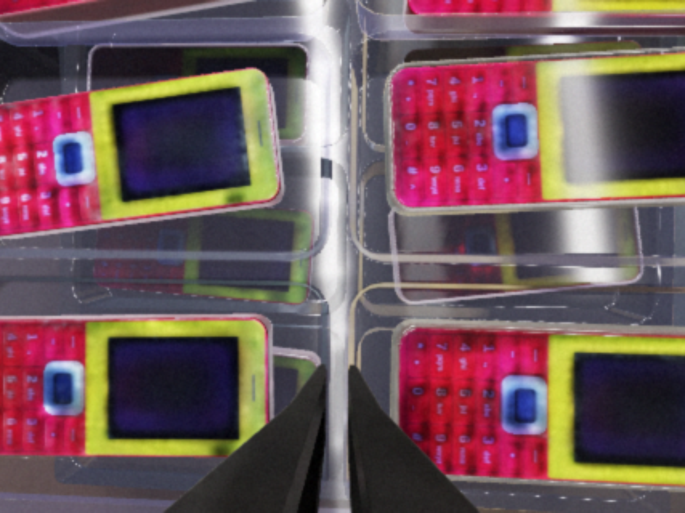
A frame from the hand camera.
Operator: From the camera, how far is the red phone seen at 18,396 (mm)? Number only.
Robot: 104
Operator: From the camera, how far is the surface at 249,323 (mm)? Number only.
Robot: 105
Operator: From the camera, how far is the surface at 587,157 (mm)? Number only.
Robot: 105
Operator: From the camera, how far is the surface at 586,156 (mm)? Number only.
Robot: 105
Operator: From the camera, how far is the surface at 506,63 (mm)? Number only.
Robot: 106
Operator: From the camera, how far is the surface at 5,215 (mm)? Number only.
Robot: 105
Operator: From this vantage point, how far off is the surface at 648,101 (mm)? Number only.
Robot: 105
